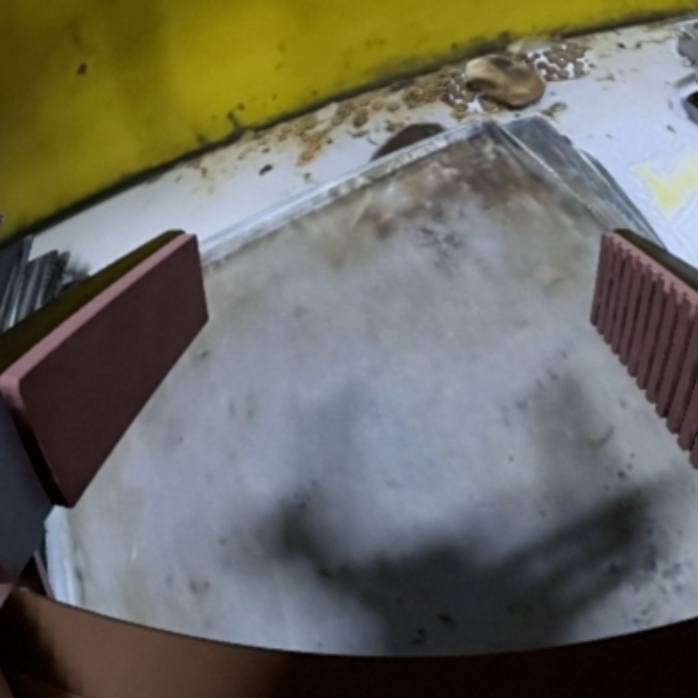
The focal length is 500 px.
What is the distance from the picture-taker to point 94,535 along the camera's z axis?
0.220m

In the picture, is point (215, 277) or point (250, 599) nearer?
point (250, 599)

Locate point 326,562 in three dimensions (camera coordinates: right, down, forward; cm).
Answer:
(-0.9, 8.3, 18.3)

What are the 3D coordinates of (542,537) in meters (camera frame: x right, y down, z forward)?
(0.068, 0.070, 0.162)

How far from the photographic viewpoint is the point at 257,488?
0.207m

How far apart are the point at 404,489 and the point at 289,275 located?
127 mm

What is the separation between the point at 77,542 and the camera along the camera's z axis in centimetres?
21.9

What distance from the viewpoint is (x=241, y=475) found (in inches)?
8.35

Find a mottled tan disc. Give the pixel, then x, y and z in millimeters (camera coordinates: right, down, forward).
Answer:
(505, 85), at (131, -219, 363)

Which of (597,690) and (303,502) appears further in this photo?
(303,502)

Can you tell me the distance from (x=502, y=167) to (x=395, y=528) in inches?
7.46

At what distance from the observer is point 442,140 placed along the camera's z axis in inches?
10.44

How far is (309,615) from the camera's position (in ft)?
0.574

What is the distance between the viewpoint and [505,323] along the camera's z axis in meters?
0.206

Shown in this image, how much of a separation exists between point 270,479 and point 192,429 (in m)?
0.051

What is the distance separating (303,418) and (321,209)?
0.399 ft

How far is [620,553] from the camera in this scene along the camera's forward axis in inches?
5.87

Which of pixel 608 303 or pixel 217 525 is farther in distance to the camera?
pixel 217 525
